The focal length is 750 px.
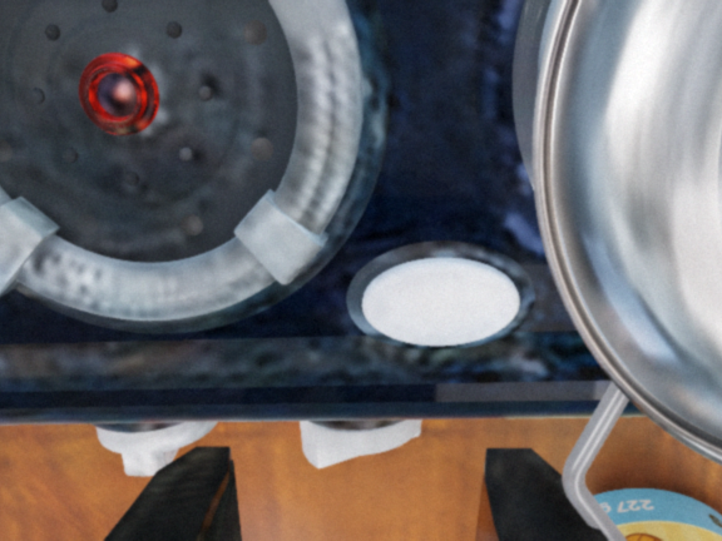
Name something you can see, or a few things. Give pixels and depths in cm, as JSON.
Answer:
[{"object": "white stove button", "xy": [413, 308], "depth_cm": 13.8}]

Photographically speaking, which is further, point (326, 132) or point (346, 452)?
point (346, 452)

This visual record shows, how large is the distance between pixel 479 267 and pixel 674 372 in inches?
1.99

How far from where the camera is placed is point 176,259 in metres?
0.140

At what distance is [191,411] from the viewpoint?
0.150 m

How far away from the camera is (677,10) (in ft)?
0.242

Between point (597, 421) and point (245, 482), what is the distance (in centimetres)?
12.5

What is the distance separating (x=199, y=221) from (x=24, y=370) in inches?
1.92

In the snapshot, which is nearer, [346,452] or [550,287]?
[550,287]

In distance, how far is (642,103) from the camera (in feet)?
0.253

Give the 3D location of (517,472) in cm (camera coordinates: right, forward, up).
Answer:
(2.5, 12.2, -3.3)

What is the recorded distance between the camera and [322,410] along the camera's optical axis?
0.486 feet

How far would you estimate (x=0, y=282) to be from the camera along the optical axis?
0.134 m

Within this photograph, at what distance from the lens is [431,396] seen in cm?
14.5

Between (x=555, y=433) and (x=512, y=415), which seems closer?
(x=512, y=415)

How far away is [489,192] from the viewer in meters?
0.134

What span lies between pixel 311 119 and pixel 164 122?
2.6 centimetres

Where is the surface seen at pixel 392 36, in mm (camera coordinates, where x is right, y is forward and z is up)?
(5, 127, 39)
